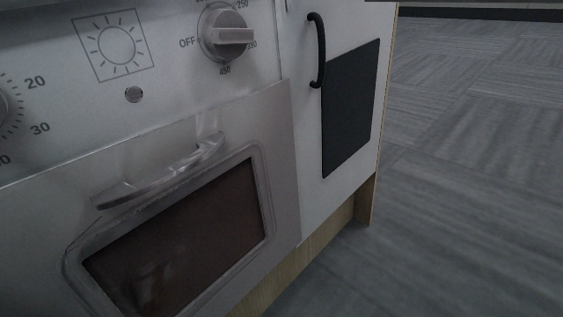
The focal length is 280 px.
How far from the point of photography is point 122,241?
0.852ft

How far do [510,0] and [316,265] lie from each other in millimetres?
681

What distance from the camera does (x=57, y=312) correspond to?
0.235 metres

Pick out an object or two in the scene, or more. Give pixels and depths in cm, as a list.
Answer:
- door (347, 107): 47.0 cm
- oven knob (230, 37): 24.2 cm

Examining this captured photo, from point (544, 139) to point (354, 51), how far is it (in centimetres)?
106.1

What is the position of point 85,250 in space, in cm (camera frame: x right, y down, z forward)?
(-16.1, 7.6, 23.3)

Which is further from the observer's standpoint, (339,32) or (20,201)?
(339,32)

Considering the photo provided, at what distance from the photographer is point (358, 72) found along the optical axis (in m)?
0.458

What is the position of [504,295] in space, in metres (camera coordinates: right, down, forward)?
(0.477, 0.292, 0.605)

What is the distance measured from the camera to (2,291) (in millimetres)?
201

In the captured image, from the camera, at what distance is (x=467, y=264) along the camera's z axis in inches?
26.38

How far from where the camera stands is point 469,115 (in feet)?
4.050

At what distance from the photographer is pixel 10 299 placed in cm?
20.7

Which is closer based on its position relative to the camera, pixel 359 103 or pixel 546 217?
pixel 359 103

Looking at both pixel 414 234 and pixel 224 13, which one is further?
pixel 414 234

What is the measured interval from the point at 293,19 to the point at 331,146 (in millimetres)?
219

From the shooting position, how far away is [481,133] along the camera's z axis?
3.656 feet

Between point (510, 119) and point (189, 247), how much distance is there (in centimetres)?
138.8
